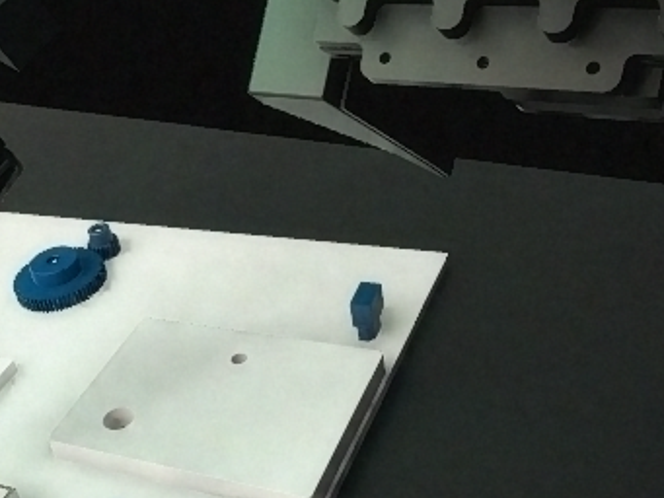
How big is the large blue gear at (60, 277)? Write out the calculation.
Real size ≈ 6.2 cm
Edges: (14, 293), (104, 263)
Apparent size = √((104 − 14)² + (293 − 263)²) = 95 px
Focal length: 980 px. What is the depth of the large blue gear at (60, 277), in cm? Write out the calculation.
Distance from the camera = focal length × real size ÷ apparent size = 980 × 6.2 ÷ 95 = 64.0 cm
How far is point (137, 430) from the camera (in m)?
0.504
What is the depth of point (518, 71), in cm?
18.0
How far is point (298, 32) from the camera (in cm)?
22.6
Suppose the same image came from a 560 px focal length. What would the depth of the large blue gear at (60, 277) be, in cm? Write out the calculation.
Distance from the camera = focal length × real size ÷ apparent size = 560 × 6.2 ÷ 95 = 36.5 cm
